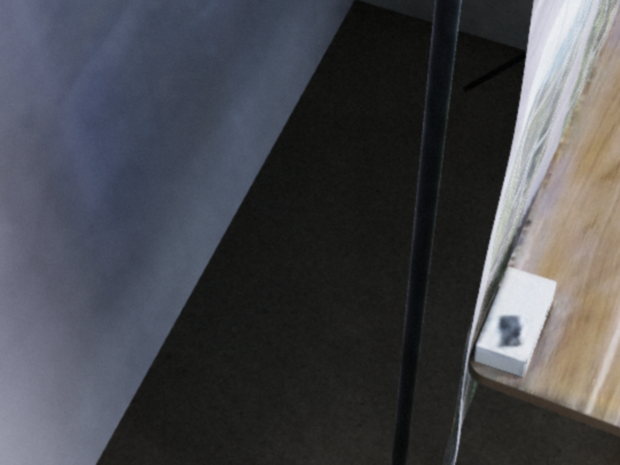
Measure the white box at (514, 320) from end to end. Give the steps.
Real size ≈ 14.6 cm
Edge pixels: (497, 368), (532, 273)
Size in the image = √((532 - 497)² + (368 - 273)²) = 101 px
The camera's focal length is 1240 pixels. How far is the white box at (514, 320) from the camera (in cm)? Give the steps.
Distance from the camera = focal length · real size / size in the image = 1240 · 14.6 / 101 = 179.2 cm
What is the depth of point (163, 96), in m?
2.360
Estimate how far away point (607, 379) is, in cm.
169.1
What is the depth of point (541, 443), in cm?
259.5
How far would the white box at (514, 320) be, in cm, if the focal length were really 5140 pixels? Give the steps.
Distance from the camera = focal length · real size / size in the image = 5140 · 14.6 / 101 = 743.0 cm
